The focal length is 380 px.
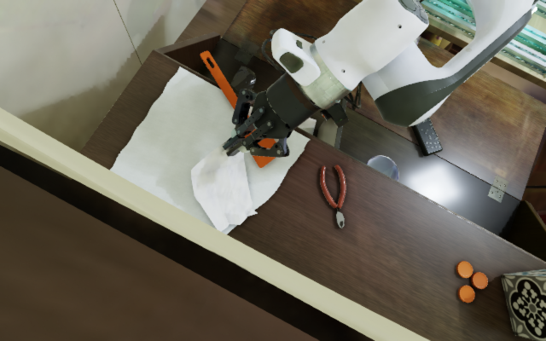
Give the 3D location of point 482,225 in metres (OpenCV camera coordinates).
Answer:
(0.575, 0.151, 1.048)

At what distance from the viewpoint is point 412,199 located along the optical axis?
76.8cm

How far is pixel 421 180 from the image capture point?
1.058 m

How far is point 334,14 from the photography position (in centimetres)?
115.4

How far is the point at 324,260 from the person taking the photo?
719mm

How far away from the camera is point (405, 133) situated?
3.562ft

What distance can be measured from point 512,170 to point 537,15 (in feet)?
1.817

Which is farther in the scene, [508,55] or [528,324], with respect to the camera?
[508,55]

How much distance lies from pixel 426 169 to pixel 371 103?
24.1 centimetres

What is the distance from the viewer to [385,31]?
0.474m

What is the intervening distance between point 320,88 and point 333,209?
29.4cm

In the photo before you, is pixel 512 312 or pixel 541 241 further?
pixel 541 241

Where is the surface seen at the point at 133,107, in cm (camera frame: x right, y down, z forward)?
(-27.2, -12.2, 74.4)

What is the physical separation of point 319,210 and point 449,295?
0.969ft

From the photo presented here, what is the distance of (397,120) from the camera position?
572mm

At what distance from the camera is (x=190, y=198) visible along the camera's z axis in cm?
71.3

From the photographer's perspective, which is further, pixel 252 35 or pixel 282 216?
pixel 252 35
